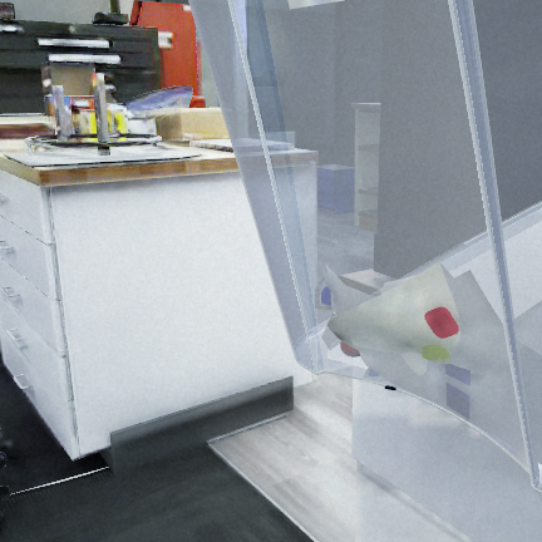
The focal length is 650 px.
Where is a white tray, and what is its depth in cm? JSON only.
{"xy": [52, 158], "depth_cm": 170.5}
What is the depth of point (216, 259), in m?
1.881
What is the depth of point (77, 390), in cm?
171.2
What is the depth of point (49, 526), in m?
1.581
